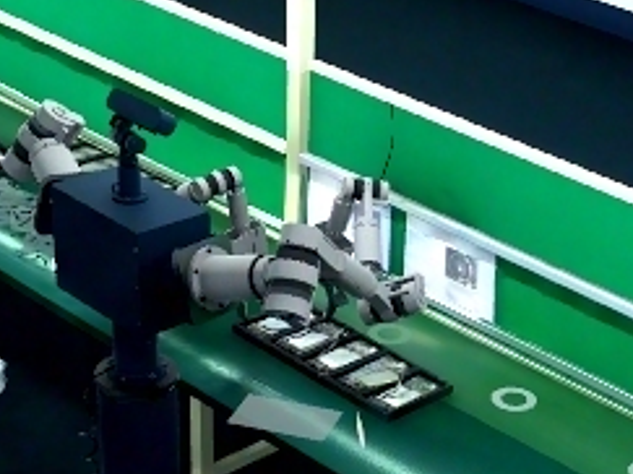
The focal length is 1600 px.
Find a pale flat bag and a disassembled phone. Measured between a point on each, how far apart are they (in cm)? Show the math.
Pale flat bag: pixel (261, 410), depth ≈ 330.9 cm
Disassembled phone: pixel (394, 399), depth ≈ 336.3 cm
Difference in the image plane ≈ 26.9 cm
Depth difference = 336.3 - 330.9 = 5.4 cm
Straight-line distance = √(difference in the image plane² + depth difference²) = √(26.9² + 5.4²) = 27.4 cm
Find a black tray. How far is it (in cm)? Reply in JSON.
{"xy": [360, 394], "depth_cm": 335.7}
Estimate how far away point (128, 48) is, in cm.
423.6
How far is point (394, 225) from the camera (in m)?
3.769
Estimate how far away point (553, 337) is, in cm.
354.2
